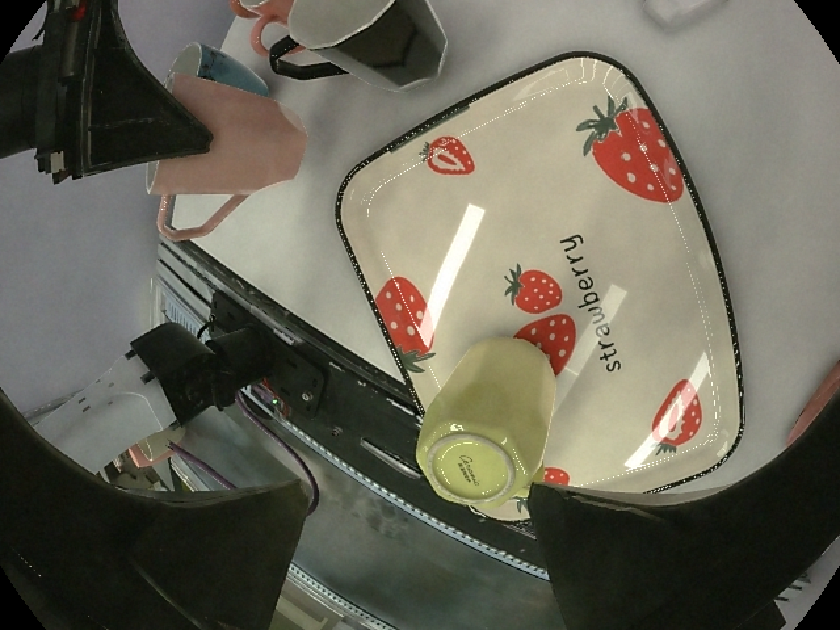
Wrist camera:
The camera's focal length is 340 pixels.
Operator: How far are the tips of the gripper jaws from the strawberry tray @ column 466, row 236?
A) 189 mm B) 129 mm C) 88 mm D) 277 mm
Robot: A
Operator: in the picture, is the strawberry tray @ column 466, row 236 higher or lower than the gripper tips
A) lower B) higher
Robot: B
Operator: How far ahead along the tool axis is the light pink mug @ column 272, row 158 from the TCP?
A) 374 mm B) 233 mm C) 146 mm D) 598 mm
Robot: C
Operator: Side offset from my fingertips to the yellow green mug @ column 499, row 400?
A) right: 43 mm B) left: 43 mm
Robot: A
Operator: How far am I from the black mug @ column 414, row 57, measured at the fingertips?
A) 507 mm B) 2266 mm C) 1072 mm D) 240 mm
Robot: D
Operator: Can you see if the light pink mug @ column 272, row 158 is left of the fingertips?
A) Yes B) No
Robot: A
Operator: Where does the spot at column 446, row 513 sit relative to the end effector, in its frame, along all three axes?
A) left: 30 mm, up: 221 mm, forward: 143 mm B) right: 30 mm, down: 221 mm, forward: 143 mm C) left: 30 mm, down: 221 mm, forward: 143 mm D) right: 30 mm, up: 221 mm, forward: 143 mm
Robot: B
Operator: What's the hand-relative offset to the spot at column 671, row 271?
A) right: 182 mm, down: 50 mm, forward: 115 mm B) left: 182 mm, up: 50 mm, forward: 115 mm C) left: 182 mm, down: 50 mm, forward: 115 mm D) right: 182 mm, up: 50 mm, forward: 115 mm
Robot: D
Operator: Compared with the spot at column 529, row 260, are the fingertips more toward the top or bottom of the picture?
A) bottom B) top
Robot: A
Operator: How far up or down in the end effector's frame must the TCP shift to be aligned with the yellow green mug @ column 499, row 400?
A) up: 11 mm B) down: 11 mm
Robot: B
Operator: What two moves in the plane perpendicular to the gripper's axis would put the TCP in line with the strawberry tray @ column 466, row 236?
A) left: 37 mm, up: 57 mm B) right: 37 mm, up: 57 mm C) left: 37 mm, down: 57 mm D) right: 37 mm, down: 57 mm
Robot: B
